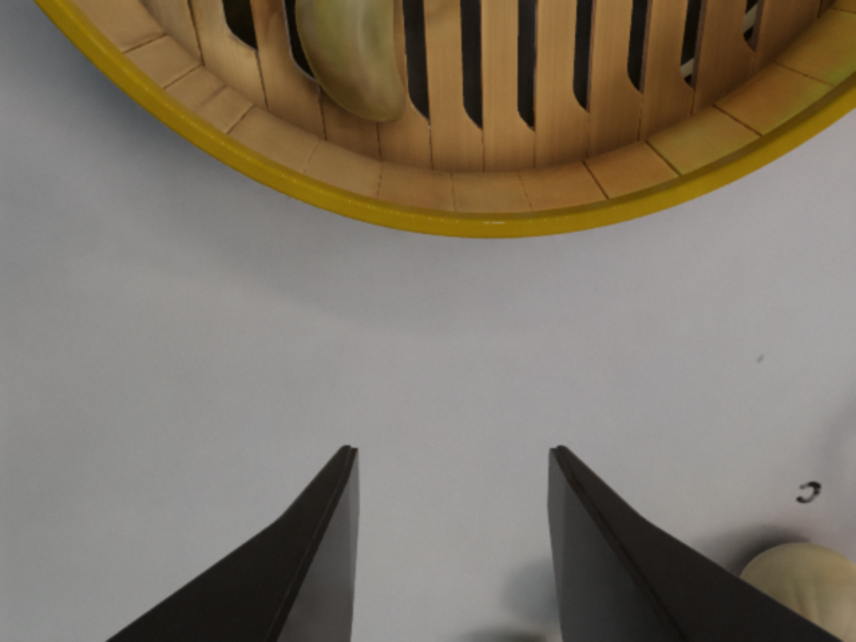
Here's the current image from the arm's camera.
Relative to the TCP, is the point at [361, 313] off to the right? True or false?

false

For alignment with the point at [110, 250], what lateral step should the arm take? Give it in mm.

left by 109 mm

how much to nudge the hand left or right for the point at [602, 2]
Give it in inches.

right by 1.5 in

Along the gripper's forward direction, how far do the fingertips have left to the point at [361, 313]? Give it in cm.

around 12.9 cm

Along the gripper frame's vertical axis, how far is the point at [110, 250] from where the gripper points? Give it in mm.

up by 30 mm

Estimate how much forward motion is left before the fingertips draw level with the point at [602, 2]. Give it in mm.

around 70 mm

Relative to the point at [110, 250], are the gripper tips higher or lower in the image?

lower

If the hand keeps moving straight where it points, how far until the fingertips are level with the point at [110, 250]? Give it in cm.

around 12.0 cm

